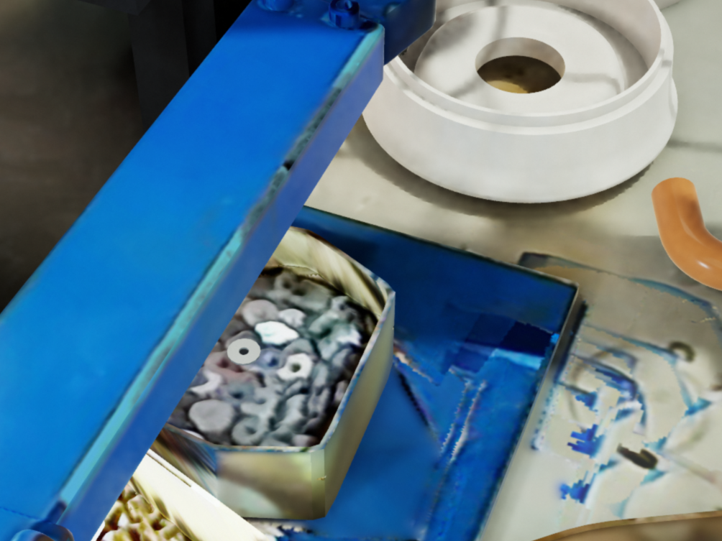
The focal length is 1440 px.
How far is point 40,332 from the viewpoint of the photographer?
0.420 m

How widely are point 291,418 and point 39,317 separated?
0.176 meters

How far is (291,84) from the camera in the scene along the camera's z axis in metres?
0.499

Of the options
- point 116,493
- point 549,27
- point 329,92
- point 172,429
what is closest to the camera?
point 116,493

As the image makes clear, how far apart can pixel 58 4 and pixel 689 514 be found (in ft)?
2.373

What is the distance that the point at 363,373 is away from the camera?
1.881ft

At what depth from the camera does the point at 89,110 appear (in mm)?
1162

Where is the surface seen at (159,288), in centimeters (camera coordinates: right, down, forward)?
(-6.0, 0.5, 43.3)

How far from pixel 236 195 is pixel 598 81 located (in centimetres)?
31.5

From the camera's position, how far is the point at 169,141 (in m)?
0.478

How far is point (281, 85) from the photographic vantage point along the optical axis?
0.499 m

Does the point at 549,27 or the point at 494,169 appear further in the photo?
the point at 549,27

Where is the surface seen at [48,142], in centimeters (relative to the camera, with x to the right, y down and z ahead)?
(-25.8, -10.6, 119.4)

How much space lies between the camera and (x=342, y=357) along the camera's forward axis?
23.67 inches

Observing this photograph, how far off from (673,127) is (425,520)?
26.7 cm

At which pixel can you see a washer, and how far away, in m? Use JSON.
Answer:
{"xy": [250, 345], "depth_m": 0.605}

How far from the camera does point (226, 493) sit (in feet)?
1.852

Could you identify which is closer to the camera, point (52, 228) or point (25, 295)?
point (25, 295)
